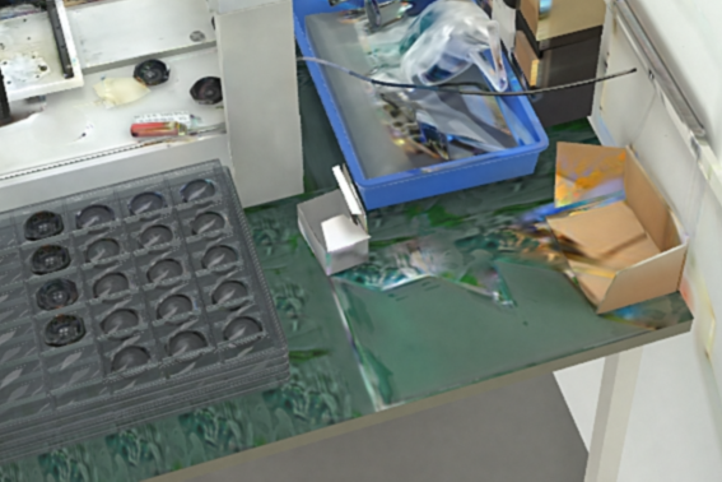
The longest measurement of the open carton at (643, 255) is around 0.8 feet.
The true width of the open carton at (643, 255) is 0.6 feet.
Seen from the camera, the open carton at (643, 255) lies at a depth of 7.4 feet.
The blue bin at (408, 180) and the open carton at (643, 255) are 1.2 feet apart.
